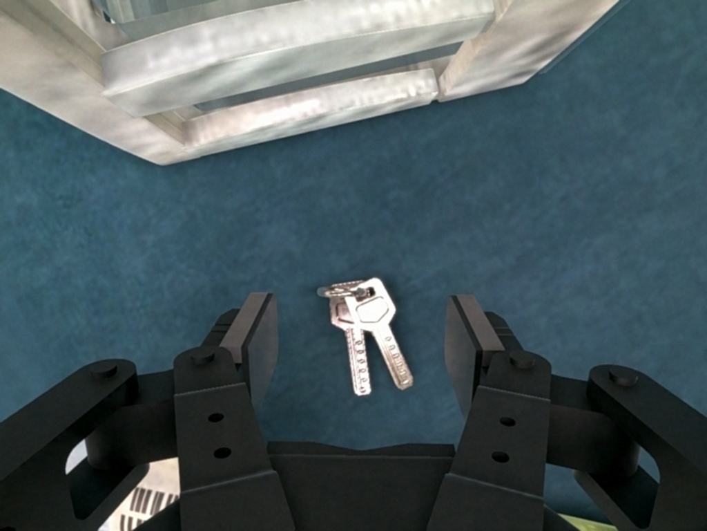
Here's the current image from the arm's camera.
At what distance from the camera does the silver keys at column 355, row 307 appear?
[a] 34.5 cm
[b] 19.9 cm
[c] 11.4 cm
[b] 19.9 cm
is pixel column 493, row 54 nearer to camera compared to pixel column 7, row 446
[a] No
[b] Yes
[a] No
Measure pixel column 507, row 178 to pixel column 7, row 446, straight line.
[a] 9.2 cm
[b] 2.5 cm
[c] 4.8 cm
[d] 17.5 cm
[d] 17.5 cm
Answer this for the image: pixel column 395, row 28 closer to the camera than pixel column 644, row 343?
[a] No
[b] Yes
[b] Yes
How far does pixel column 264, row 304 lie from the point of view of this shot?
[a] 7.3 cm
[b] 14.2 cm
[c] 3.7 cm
[b] 14.2 cm
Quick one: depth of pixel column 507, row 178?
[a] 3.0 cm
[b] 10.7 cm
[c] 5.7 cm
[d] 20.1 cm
[d] 20.1 cm
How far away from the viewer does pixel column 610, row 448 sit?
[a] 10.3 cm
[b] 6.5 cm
[a] 10.3 cm
